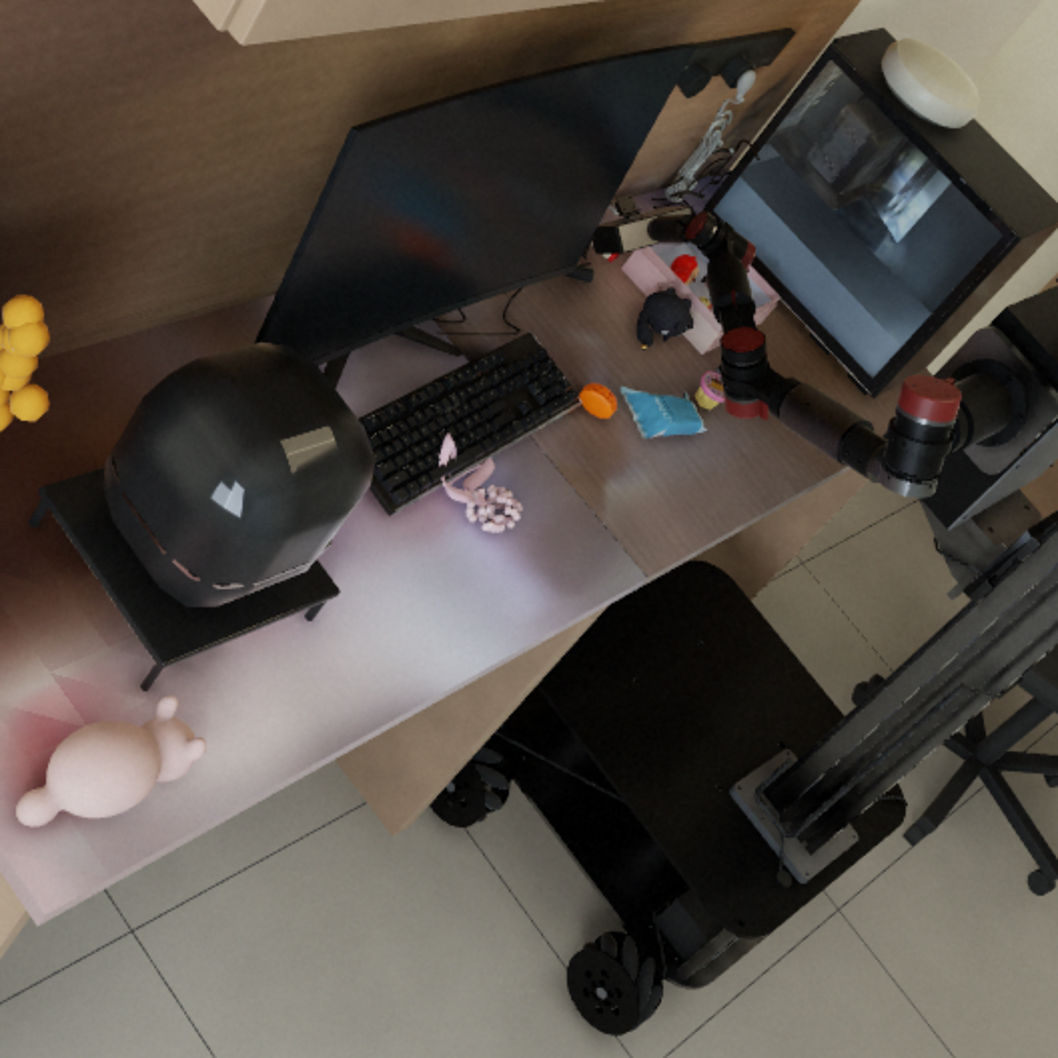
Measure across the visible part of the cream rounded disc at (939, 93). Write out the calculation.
True size ≈ 18.1 cm
Edges: (889, 44), (967, 121)
Apparent size = sqrt((967 - 889)^2 + (121 - 44)^2) = 110 px
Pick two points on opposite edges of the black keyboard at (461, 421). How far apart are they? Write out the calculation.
True size ≈ 13.3 cm
Edges: (436, 378), (484, 460)
Apparent size = sqrt((484 - 436)^2 + (460 - 378)^2) = 95 px
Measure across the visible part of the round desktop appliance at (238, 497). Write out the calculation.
True size ≈ 32.6 cm
Edges: (104, 589), (356, 417)
Apparent size = sqrt((356 - 104)^2 + (589 - 417)^2) = 305 px
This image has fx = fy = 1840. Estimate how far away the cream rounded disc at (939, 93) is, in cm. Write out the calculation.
Distance from the camera = focal length * true size / apparent size = 1840 * 18.1 / 110 = 302.8 cm
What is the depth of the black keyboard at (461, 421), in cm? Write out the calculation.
Distance from the camera = focal length * true size / apparent size = 1840 * 13.3 / 95 = 257.6 cm
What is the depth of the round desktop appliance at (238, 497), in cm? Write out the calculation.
Distance from the camera = focal length * true size / apparent size = 1840 * 32.6 / 305 = 196.7 cm
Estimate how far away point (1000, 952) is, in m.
3.535
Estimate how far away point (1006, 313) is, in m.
2.439
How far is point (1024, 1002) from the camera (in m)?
3.480
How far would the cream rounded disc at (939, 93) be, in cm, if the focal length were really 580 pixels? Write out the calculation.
Distance from the camera = focal length * true size / apparent size = 580 * 18.1 / 110 = 95.4 cm
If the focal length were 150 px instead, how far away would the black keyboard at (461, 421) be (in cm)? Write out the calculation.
Distance from the camera = focal length * true size / apparent size = 150 * 13.3 / 95 = 21.0 cm
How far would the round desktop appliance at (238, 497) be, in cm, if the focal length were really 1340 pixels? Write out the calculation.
Distance from the camera = focal length * true size / apparent size = 1340 * 32.6 / 305 = 143.2 cm
